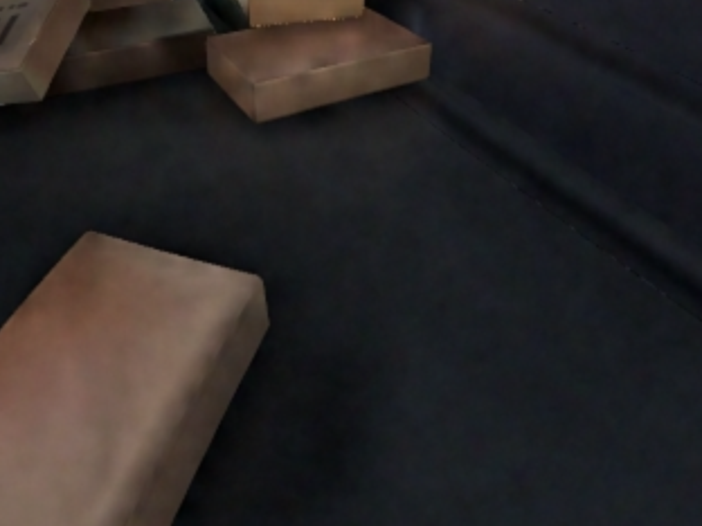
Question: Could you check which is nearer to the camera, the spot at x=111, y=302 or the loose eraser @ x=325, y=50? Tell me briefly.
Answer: The spot at x=111, y=302, by the look of it.

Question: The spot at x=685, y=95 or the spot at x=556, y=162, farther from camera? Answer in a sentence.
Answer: The spot at x=556, y=162 is farther.

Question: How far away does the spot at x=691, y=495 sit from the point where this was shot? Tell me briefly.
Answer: Somewhere near 0.061m.

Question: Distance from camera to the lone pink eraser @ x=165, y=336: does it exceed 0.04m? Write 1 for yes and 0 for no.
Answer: 1

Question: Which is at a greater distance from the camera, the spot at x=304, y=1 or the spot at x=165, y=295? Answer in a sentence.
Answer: The spot at x=304, y=1 is the farther one.

